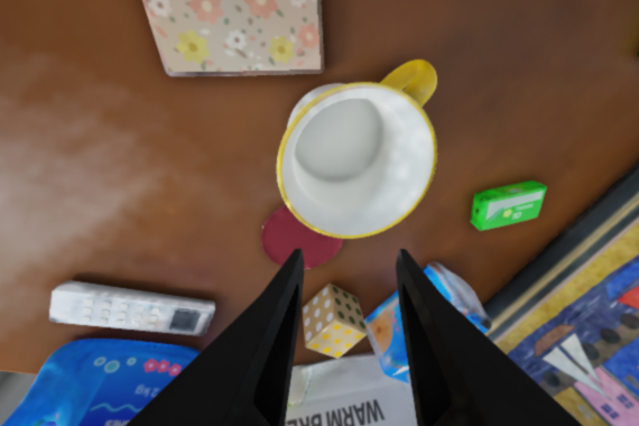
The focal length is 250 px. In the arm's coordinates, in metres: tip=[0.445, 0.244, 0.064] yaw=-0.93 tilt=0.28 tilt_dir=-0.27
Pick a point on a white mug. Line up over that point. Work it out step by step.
White mug: at (370, 185)
Where the gripper would land: (318, 162)
Offset right in the picture: about 0.041 m
Offset up in the picture: about -0.013 m
Picture right, in the arm's axes = (cos(yaw), sin(yaw)) = (cos(-0.93), sin(-0.93)) = (0.598, -0.802)
Picture up, in the arm's axes = (-sin(yaw), cos(yaw)) = (0.802, 0.598)
Move = offset right * picture right + offset up * picture up = 0.041 * (0.598, -0.802) + (-0.013) * (0.802, 0.598) = (0.014, -0.041) m
Target = tip + move = (0.445, 0.244) + (0.014, -0.041) = (0.459, 0.203) m
Distance to move = sqrt(0.014^2 + (-0.041)^2) = 0.043 m
Lined up before moving (within 0.02 m)? 0.043 >= 0.02, so no
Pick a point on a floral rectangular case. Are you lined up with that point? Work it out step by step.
Floral rectangular case: at (249, 31)
Where the gripper would land: (318, 162)
Offset right in the picture: about -0.042 m
Offset up in the picture: about 0.100 m
Picture right, in the arm's axes = (cos(yaw), sin(yaw)) = (cos(-0.93), sin(-0.93)) = (0.598, -0.802)
Picture up, in the arm's axes = (-sin(yaw), cos(yaw)) = (0.802, 0.598)
Move = offset right * picture right + offset up * picture up = -0.042 * (0.598, -0.802) + 0.100 * (0.802, 0.598) = (0.055, 0.093) m
Target = tip + move = (0.445, 0.244) + (0.055, 0.093) = (0.500, 0.337) m
Distance to move = sqrt(0.055^2 + 0.093^2) = 0.108 m
Lined up (within 0.02 m)? 0.108 >= 0.02, so no
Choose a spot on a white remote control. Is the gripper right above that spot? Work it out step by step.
White remote control: at (92, 301)
Where the gripper would land: (318, 162)
Offset right in the picture: about -0.220 m
Offset up in the picture: about -0.115 m
Picture right, in the arm's axes = (cos(yaw), sin(yaw)) = (cos(-0.93), sin(-0.93)) = (0.598, -0.802)
Picture up, in the arm's axes = (-sin(yaw), cos(yaw)) = (0.802, 0.598)
Move = offset right * picture right + offset up * picture up = -0.220 * (0.598, -0.802) + (-0.115) * (0.802, 0.598) = (-0.224, 0.108) m
Target = tip + move = (0.445, 0.244) + (-0.224, 0.108) = (0.221, 0.352) m
Distance to move = sqrt((-0.224)^2 + 0.108^2) = 0.249 m
Lined up (within 0.02 m)? 0.249 >= 0.02, so no
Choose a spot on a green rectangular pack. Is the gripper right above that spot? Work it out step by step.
Green rectangular pack: at (494, 204)
Where the gripper would land: (318, 162)
Offset right in the picture: about 0.197 m
Offset up in the picture: about -0.063 m
Picture right, in the arm's axes = (cos(yaw), sin(yaw)) = (cos(-0.93), sin(-0.93)) = (0.598, -0.802)
Picture up, in the arm's axes = (-sin(yaw), cos(yaw)) = (0.802, 0.598)
Move = offset right * picture right + offset up * picture up = 0.197 * (0.598, -0.802) + (-0.063) * (0.802, 0.598) = (0.067, -0.196) m
Target = tip + move = (0.445, 0.244) + (0.067, -0.196) = (0.512, 0.048) m
Distance to move = sqrt(0.067^2 + (-0.196)^2) = 0.207 m
Lined up (within 0.02 m)? 0.207 >= 0.02, so no
